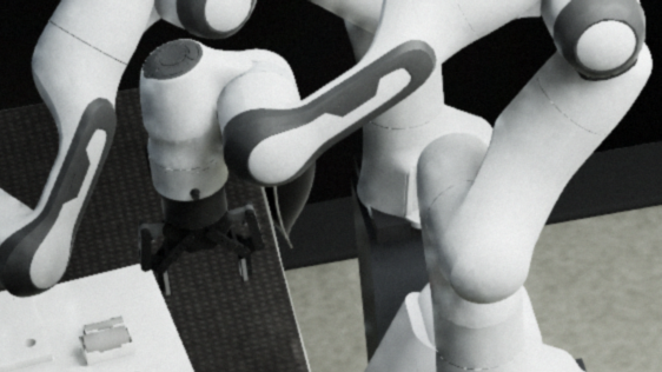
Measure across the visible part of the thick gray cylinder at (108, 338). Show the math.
True span ≈ 6.1 cm
Edge pixels: (83, 345), (129, 334)
Span in the image = √((129 - 83)² + (345 - 334)²) = 47 px
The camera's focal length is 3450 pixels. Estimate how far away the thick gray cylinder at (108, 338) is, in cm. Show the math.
Distance = focal length · true span / span in the image = 3450 · 6.1 / 47 = 447.8 cm
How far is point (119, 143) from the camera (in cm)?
486.5
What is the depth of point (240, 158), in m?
3.85
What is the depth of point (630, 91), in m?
3.95
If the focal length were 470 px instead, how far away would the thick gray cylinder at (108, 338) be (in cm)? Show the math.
Distance = focal length · true span / span in the image = 470 · 6.1 / 47 = 61.0 cm
